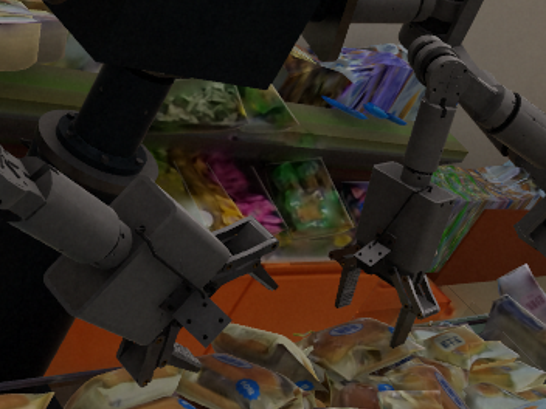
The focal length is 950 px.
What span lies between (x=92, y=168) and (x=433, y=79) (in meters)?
0.42

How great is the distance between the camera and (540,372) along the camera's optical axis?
1.35 metres

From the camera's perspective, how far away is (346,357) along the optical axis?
1.12m

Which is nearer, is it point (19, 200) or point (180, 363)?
point (19, 200)

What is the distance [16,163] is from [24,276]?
2.303 ft

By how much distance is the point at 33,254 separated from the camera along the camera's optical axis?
119.5 cm

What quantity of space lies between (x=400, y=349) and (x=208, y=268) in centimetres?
54.7

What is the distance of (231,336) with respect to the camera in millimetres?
1104

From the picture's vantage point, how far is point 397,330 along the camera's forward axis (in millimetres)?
1120

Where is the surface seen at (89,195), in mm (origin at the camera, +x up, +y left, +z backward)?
(5, 110, -577)

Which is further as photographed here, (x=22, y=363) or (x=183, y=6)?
(x=22, y=363)

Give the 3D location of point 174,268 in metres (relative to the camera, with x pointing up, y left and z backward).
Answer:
(-0.043, 0.066, -0.640)

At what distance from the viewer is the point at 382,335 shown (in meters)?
1.17

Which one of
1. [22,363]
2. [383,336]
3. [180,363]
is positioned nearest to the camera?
[180,363]

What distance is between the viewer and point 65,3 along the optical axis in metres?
1.04

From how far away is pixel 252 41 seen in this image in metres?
1.13

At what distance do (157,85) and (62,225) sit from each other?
0.60 meters
